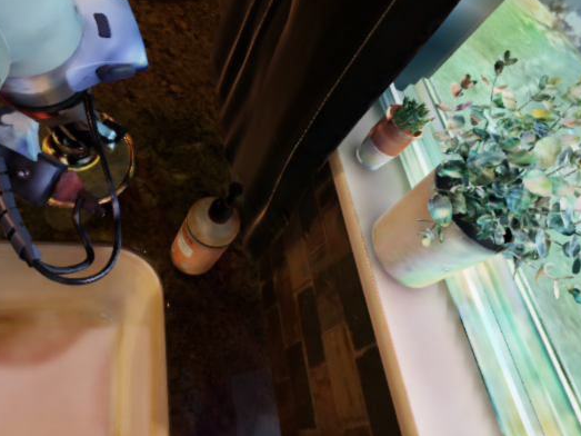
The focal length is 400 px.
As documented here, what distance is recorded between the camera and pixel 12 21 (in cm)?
23.2

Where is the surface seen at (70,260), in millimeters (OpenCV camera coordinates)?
(-308, 60, 568)

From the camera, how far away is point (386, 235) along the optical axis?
0.375 metres

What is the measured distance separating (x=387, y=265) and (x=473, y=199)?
0.103m

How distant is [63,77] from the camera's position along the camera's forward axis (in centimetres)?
30.6

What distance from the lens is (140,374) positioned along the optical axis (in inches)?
22.88

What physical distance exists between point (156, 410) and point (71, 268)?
0.295 metres

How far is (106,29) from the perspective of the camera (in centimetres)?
32.1

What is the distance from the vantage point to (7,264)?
1.764 feet

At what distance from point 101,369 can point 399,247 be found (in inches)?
21.91

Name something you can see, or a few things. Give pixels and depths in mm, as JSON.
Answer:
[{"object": "orange label soap bottle", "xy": [202, 241], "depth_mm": 500}, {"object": "small terracotta pot", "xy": [378, 148], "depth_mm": 420}, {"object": "potted plant", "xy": [427, 236], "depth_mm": 289}]

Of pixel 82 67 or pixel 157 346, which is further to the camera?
pixel 157 346

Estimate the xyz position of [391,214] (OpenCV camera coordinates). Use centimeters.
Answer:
(9.4, -0.4, 37.7)

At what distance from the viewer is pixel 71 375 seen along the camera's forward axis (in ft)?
2.120

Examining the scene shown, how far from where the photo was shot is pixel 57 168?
0.321m

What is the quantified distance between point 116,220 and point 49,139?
9.69 inches

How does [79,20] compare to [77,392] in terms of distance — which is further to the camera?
[77,392]

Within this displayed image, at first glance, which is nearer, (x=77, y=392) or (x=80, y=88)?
(x=80, y=88)
